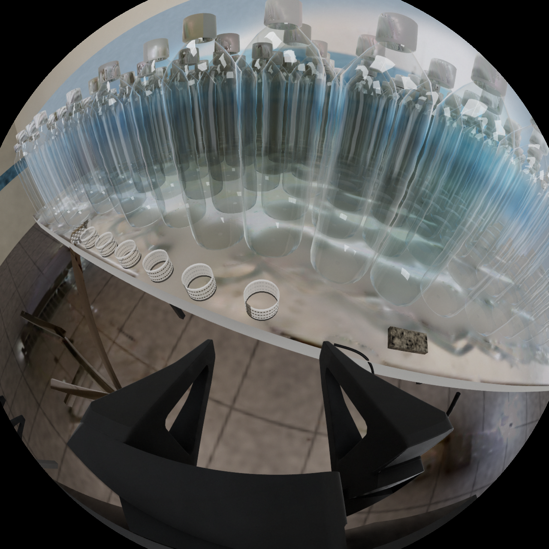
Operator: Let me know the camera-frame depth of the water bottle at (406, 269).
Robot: about 6.4 inches
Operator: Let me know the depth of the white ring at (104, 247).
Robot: about 8.7 inches
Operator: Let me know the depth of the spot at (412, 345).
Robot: about 6.6 inches
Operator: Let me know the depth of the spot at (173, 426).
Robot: about 2.9 inches
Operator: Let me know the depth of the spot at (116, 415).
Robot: about 1.4 inches
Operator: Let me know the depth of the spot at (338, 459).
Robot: about 2.5 inches
